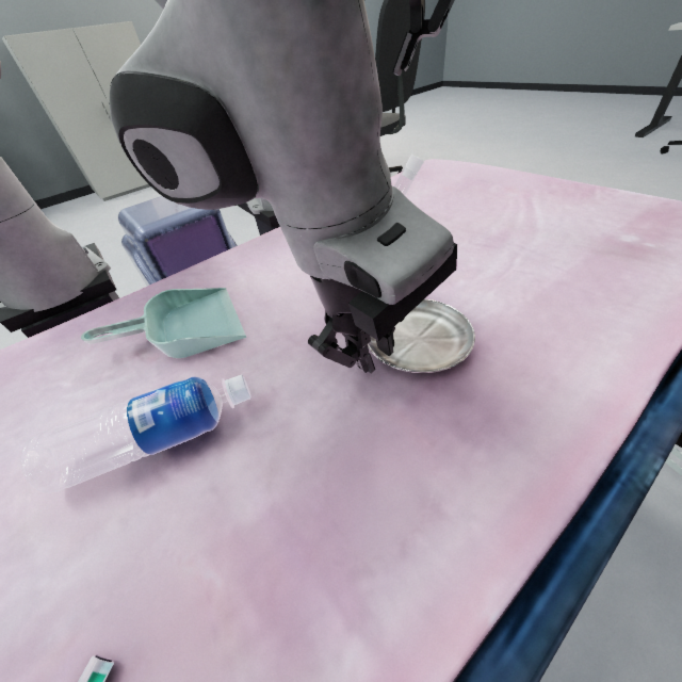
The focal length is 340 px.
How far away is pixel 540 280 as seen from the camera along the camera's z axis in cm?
51.0

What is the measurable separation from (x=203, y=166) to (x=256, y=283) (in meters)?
0.39

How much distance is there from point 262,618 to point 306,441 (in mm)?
147

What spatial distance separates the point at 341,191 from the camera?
205 mm

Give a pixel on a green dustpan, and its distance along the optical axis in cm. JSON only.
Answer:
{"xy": [169, 331], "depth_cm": 51.3}

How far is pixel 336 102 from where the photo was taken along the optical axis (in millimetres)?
169

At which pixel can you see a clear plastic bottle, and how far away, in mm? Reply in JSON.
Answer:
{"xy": [201, 406], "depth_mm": 340}

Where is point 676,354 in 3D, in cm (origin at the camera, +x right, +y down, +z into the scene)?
(37.7, 1.5, 37.8)

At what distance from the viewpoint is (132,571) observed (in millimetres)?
286

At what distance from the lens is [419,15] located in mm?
365

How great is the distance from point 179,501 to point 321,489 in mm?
138

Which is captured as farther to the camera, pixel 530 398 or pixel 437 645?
pixel 530 398

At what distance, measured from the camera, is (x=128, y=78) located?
0.622 feet

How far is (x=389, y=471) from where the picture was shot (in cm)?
32.4

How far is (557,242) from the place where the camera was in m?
0.58

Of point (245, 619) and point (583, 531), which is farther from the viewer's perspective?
point (583, 531)

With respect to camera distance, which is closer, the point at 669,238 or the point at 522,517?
the point at 522,517

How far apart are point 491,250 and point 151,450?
1.902ft

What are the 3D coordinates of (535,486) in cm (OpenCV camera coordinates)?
(17.0, 12.7, 29.4)
